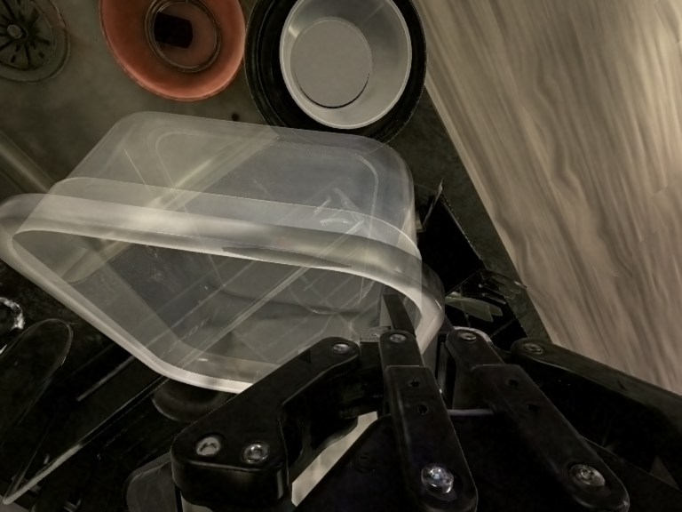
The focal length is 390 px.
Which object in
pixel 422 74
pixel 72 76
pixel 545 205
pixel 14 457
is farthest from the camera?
pixel 545 205

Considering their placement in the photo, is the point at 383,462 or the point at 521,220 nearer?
the point at 383,462

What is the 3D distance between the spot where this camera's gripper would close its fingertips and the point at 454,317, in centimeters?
28.4

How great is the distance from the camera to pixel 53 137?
513 mm

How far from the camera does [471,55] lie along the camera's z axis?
1274mm

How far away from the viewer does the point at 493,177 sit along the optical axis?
1448 millimetres

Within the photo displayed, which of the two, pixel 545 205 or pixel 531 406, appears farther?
pixel 545 205

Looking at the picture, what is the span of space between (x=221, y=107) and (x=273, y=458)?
54.4 centimetres

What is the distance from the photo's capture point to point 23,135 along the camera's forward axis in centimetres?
50.4

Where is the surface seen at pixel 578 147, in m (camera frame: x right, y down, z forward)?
(0.893, -0.409, 1.473)

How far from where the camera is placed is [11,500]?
1.093 ft

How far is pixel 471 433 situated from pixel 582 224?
1.806 m

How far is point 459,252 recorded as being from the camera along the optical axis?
15.37 inches

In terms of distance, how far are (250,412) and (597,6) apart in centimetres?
171.9

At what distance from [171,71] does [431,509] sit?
55.5 cm

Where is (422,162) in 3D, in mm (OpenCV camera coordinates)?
(98, -113, 473)

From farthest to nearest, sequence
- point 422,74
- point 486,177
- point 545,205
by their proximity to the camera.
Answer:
point 545,205
point 486,177
point 422,74

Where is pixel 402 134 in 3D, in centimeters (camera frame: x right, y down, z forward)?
(7.2, -14.1, 45.6)

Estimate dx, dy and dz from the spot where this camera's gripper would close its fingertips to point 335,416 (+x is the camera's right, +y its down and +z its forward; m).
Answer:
(-0.030, 0.023, -0.050)

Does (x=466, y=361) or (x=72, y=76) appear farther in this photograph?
(x=72, y=76)

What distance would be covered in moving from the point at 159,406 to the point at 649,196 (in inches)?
76.60

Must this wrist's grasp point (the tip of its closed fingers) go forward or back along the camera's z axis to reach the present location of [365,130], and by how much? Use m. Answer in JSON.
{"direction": "forward", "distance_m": 0.255}

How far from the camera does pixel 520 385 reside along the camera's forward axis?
0.304 ft

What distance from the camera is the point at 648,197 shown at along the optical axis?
1.623 meters

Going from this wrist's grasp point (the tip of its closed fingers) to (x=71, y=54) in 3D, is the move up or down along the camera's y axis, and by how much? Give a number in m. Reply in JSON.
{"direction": "up", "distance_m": 0.277}

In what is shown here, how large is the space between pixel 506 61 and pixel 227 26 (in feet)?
3.722

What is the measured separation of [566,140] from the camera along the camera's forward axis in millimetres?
1452
